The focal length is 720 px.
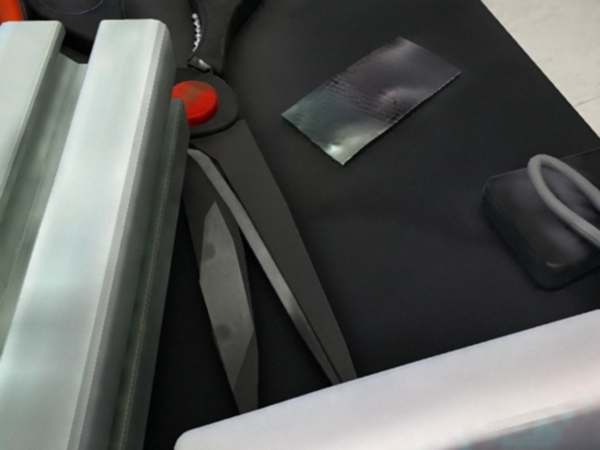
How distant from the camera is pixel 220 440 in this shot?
106 millimetres

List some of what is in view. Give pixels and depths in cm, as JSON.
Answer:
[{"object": "scissors", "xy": [210, 146], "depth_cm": 19.5}]

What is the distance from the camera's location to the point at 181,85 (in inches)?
7.96

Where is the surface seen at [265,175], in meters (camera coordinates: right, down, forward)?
(-0.009, -0.013, 0.188)

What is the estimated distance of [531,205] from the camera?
0.174 meters

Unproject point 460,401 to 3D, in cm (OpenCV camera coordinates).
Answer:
(2.4, 2.7, 10.8)

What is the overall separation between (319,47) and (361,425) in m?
0.150

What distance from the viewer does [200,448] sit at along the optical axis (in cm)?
10.5

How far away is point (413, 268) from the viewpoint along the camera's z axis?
0.579 feet

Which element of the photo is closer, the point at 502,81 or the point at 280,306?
the point at 280,306

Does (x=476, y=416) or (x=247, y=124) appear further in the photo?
(x=247, y=124)

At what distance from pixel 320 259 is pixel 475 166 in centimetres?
5.2

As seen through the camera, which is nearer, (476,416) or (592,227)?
(476,416)

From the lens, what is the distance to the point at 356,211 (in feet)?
0.617

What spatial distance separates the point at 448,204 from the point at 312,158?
0.040m

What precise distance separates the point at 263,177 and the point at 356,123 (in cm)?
3.6

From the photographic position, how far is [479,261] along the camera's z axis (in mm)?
177

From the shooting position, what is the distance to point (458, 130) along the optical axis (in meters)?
0.204
